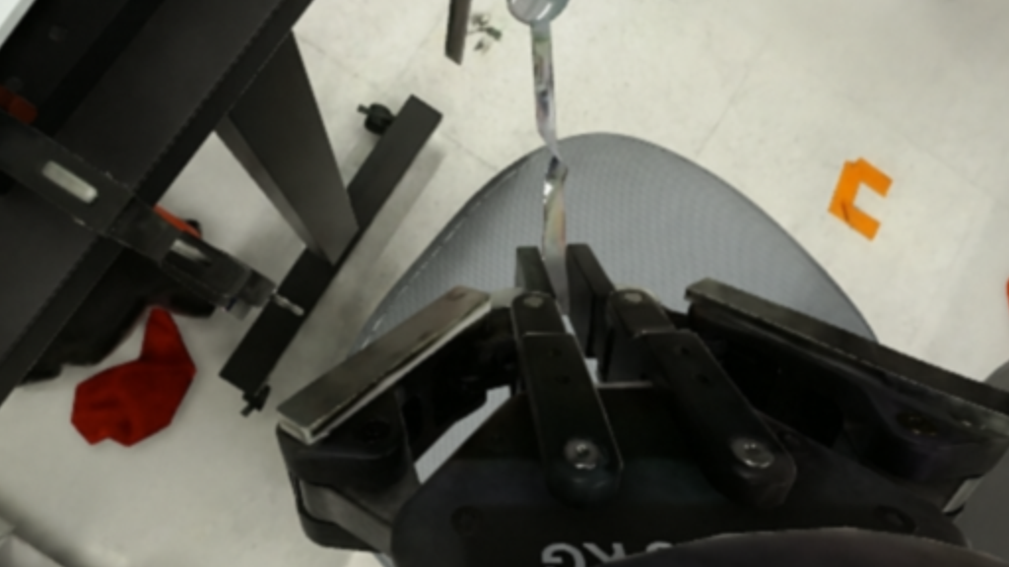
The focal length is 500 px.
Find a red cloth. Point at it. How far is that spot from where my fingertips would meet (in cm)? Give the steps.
Where the fingertips would meet: at (550, 270), depth ≈ 17.1 cm
Red cloth: at (117, 416), depth ≈ 86.8 cm
Forward = object depth - fingertip depth = 86.8 - 17.1 = 69.7 cm
Right of the fingertips ≈ -62.5 cm
Down from the fingertips ≈ 18.5 cm
Total distance = √(forward² + right² + down²) = √(69.7² + (-62.5)² + 18.5²) = 95.4 cm
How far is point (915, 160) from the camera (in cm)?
113.8
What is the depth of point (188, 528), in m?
0.90
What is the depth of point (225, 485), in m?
0.92
